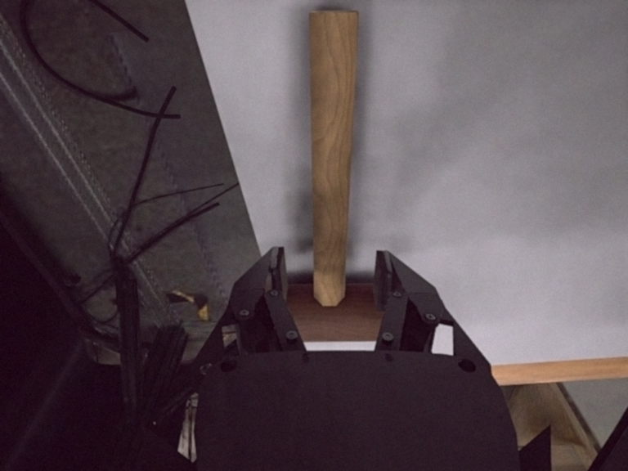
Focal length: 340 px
1. Along the viewing direction, how far away is the mallet near (x=355, y=307)?
7.9 in
2. Along the viewing direction, how far away is the spot at (x=471, y=377)?
3.2 in
3. Along the viewing direction, how far away is the spot at (x=227, y=450)?
2.7 in
4. Along the viewing direction, how far away is the spot at (x=405, y=410)?
3.0 in
5. Along the viewing direction, how far away is the spot at (x=208, y=341)?
4.6 in
6. Along the viewing direction, how far away is the spot at (x=184, y=171)?
33.0 in
7. The spot at (x=216, y=333) or the spot at (x=462, y=410): which one is nearer the camera?
the spot at (x=462, y=410)
